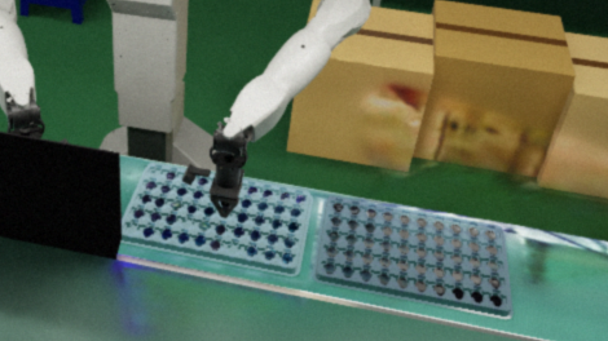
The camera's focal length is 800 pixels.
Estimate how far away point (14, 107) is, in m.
1.84
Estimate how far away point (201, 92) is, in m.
3.80
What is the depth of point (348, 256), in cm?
185.2
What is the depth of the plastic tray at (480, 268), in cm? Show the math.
Physical size ~ 43.4 cm
Edges: (318, 238), (509, 273)
Size in pixels = sqrt((509 - 318)**2 + (273 - 238)**2) = 194 px
Depth = focal length * physical size / size in pixels = 800 * 43.4 / 194 = 179.0 cm
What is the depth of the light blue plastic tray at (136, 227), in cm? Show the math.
Physical size ~ 43.2 cm
Edges: (130, 199), (306, 235)
Size in pixels = sqrt((306 - 130)**2 + (235 - 199)**2) = 180 px
Depth = focal length * physical size / size in pixels = 800 * 43.2 / 180 = 192.0 cm
